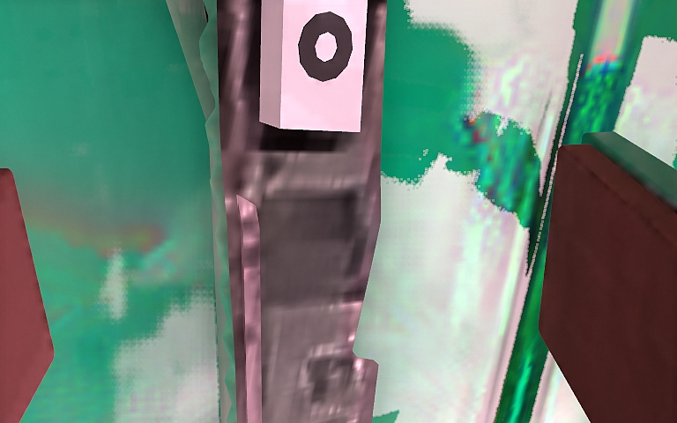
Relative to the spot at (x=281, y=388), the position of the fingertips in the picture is higher.
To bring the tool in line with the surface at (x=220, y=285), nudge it left.
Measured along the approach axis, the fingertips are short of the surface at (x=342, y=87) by 0.8 cm.
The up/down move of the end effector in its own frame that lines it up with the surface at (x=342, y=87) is 1.6 cm up.
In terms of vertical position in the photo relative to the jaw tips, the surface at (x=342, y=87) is further up.
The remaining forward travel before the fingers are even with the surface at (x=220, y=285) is 2.0 cm.
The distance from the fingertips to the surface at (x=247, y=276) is 1.6 cm.
